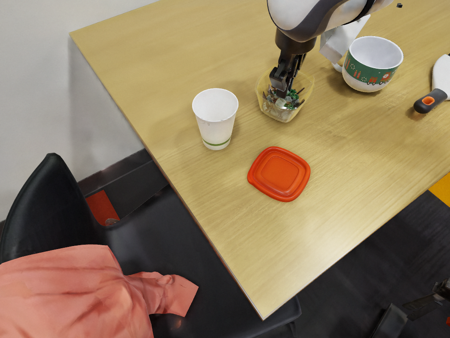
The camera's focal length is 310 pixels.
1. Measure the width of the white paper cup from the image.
0.081 meters
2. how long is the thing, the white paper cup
0.123 meters
